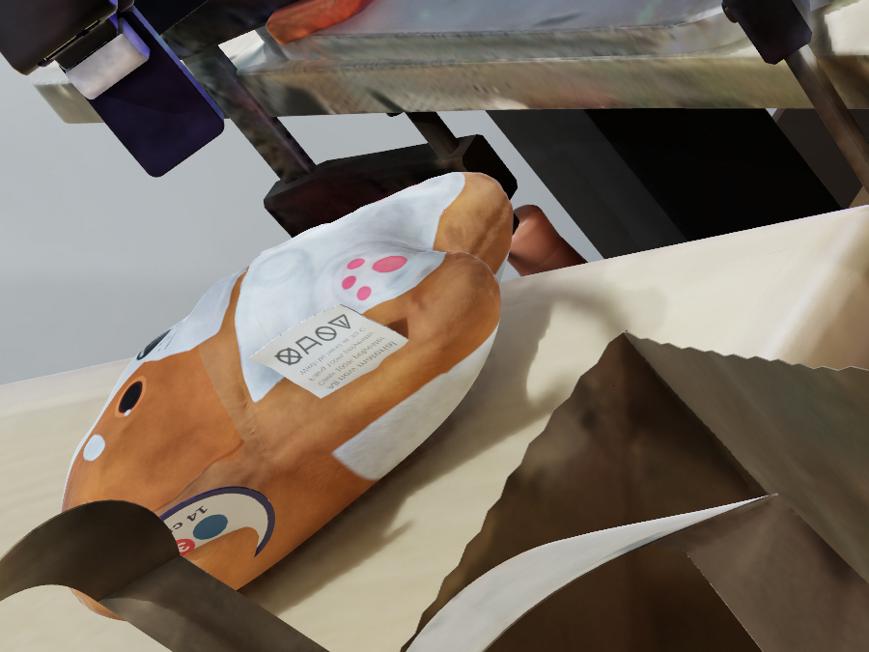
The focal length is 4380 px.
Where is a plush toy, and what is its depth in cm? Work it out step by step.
Pixel: (310, 414)
Endpoints: (222, 278), (385, 474)
Size in the image = √((385 − 222)² + (474 − 278)²) = 255 px
Physical size ≈ 6.3 cm
Distance = focal length × physical size / size in the image = 4380 × 6.3 / 255 = 108.2 cm
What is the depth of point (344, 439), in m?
1.05
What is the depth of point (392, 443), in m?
1.05
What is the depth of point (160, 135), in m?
1.02
